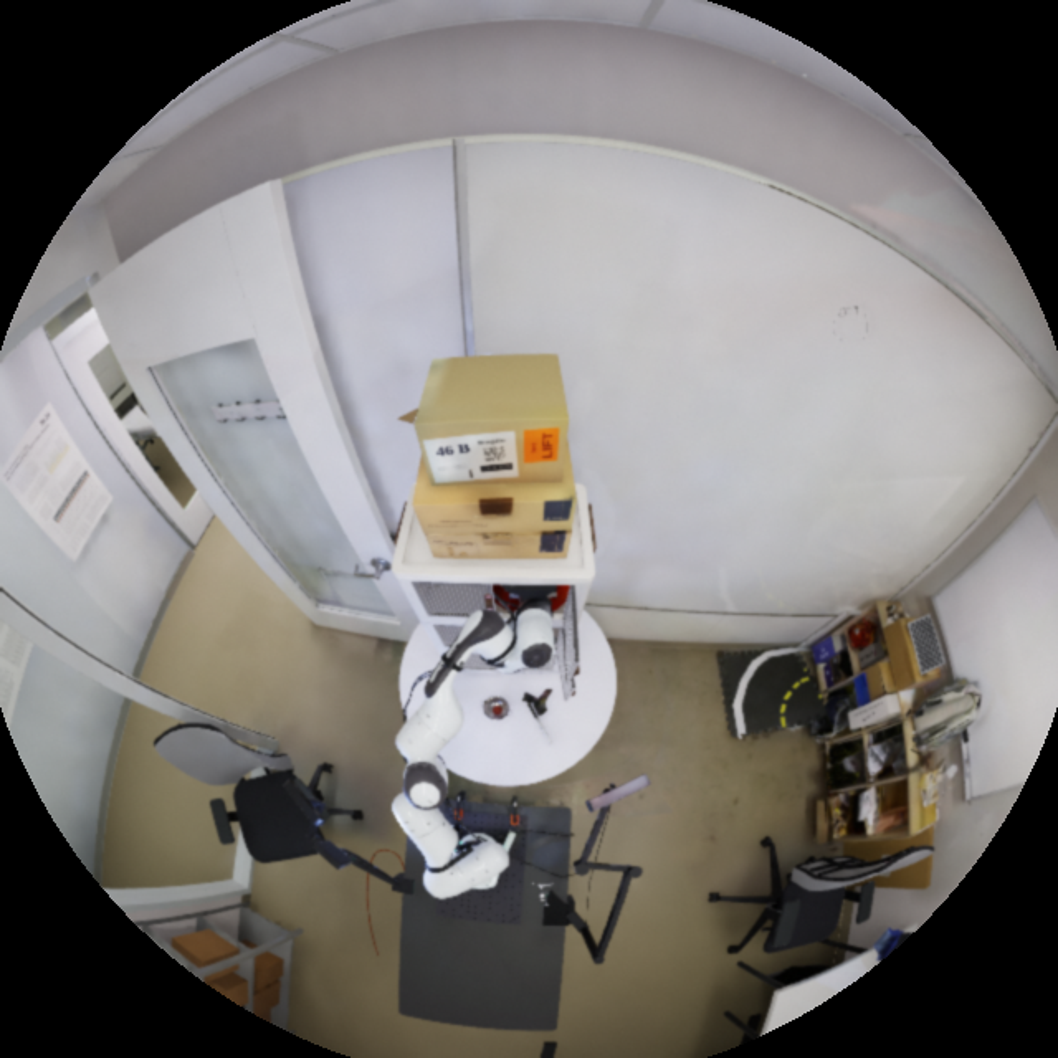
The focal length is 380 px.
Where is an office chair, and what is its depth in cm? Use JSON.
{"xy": [795, 873], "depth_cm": 94.9}
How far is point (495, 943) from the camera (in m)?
0.80
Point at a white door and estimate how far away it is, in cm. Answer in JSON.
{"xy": [235, 283], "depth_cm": 58.1}
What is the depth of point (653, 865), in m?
1.48
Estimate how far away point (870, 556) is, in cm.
132.4
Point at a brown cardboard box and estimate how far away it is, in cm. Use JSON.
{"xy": [501, 543], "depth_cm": 82.5}
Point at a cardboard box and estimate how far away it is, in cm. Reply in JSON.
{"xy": [483, 419], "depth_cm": 60.9}
